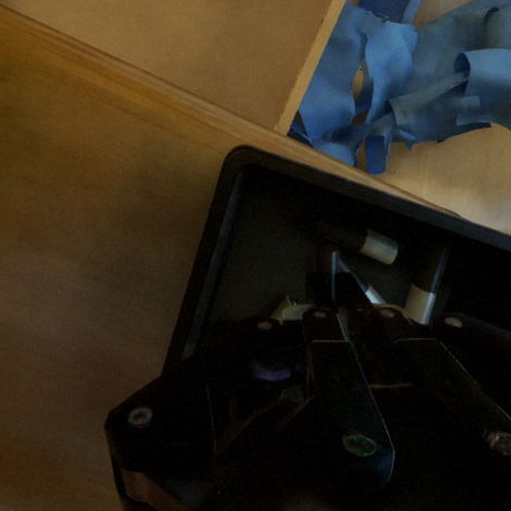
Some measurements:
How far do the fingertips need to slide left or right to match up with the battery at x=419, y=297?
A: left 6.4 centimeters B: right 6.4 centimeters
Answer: B
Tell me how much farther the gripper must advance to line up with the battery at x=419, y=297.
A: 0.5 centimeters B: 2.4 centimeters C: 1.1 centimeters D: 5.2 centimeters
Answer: D
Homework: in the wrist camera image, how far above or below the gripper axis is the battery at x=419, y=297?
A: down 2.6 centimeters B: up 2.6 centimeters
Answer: A
